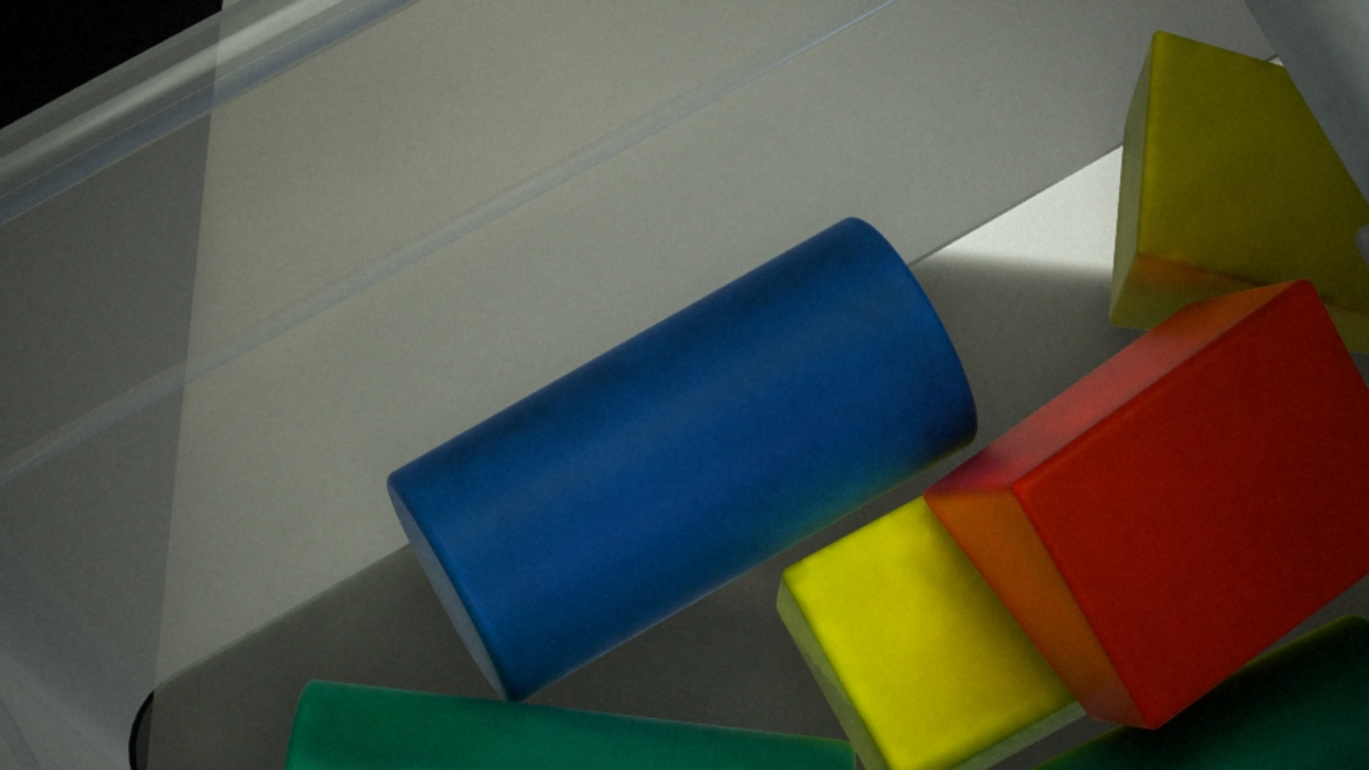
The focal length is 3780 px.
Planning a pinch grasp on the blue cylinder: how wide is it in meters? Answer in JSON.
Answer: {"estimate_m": 0.029}
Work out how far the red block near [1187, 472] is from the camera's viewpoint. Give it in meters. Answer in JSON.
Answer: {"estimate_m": 0.392}
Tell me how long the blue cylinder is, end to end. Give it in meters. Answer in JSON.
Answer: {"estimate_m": 0.063}
